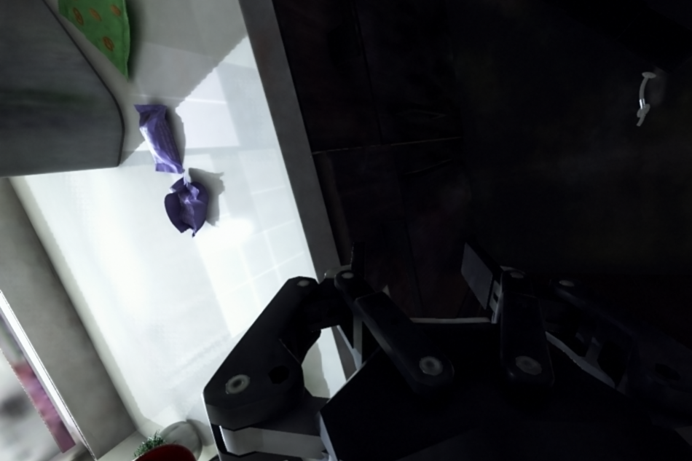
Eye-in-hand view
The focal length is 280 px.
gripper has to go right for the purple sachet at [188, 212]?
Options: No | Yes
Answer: No
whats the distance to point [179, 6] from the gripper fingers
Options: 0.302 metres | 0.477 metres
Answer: 0.302 metres
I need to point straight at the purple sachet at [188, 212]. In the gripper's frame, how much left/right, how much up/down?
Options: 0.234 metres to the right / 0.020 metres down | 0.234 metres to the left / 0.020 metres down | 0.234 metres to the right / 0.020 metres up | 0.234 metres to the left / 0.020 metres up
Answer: 0.234 metres to the left / 0.020 metres down
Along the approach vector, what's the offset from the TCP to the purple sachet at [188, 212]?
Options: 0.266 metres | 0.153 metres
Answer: 0.153 metres
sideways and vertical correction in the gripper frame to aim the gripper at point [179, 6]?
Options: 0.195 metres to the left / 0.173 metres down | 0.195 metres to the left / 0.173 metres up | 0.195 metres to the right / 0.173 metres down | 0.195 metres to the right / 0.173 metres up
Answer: 0.195 metres to the left / 0.173 metres up
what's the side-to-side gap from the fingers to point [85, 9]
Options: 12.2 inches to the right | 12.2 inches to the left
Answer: 12.2 inches to the left
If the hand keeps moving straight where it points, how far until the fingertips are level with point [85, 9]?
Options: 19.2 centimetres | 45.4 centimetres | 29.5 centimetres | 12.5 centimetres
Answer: 19.2 centimetres
